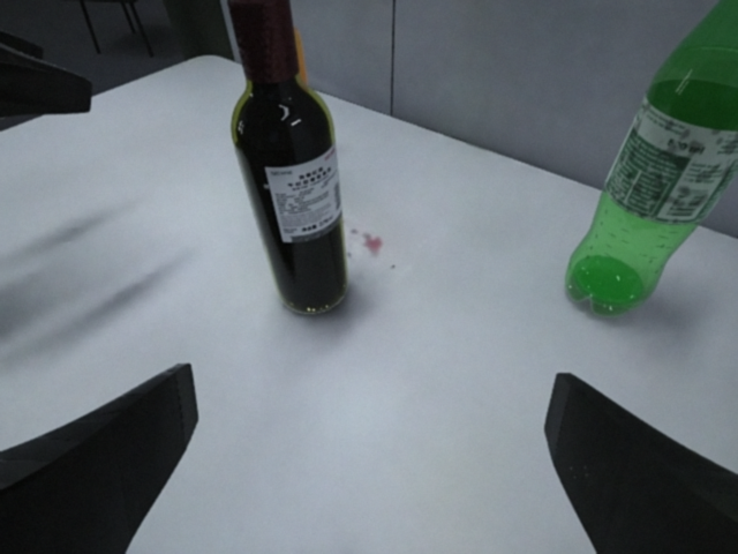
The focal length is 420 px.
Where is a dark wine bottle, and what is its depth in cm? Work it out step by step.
Pixel: (272, 164)
Edges: (237, 160), (336, 150)
Size in pixels = sqrt((336 - 237)^2 + (160 - 150)^2) = 100 px
True size ≈ 5.8 cm
Distance = focal length * true size / size in pixels = 420 * 5.8 / 100 = 24.4 cm
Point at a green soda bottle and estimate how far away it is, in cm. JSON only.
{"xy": [695, 102], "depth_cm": 21.0}
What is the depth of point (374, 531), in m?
0.24
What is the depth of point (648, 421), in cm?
27.5
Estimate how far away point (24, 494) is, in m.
0.06
